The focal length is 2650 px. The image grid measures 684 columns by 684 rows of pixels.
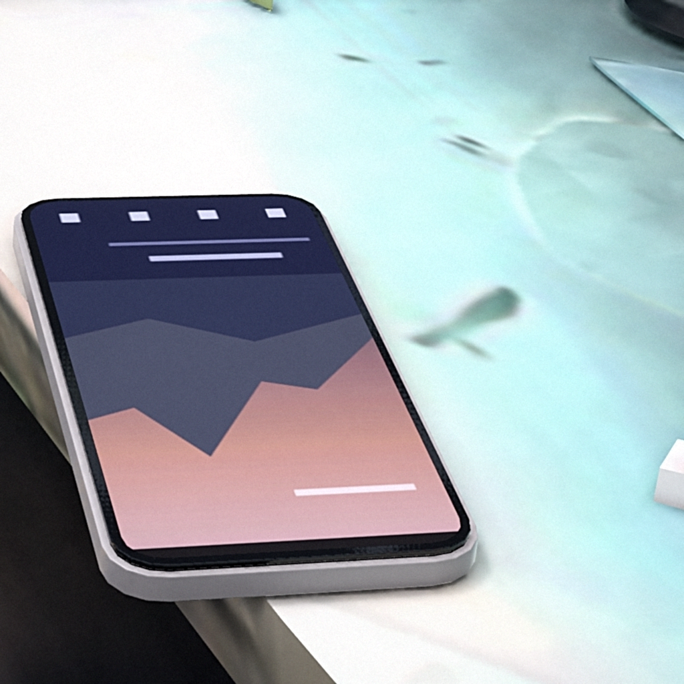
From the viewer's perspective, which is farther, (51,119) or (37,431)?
(37,431)

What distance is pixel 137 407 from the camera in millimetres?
521

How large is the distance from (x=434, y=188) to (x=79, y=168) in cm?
8.5

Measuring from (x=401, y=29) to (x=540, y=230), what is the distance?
11.6cm

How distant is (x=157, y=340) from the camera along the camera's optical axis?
54.4 cm

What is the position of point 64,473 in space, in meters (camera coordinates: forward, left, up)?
(1.080, 0.113, -0.054)

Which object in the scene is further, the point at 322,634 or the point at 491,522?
the point at 491,522

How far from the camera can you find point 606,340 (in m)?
0.579

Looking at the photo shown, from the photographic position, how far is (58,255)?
0.572 m

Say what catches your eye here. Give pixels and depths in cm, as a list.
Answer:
- smartphone (177,446): 51.0 cm

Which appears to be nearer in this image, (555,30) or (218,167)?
(218,167)

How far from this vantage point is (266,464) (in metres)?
0.507

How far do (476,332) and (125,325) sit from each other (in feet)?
0.260

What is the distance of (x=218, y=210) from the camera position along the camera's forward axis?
0.597 m

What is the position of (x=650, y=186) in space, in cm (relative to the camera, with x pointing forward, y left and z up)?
(64.7, -7.5, 3.8)

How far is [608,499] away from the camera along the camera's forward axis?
0.523m

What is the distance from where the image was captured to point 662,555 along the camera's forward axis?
0.508 meters

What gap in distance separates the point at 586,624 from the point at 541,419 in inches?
2.81
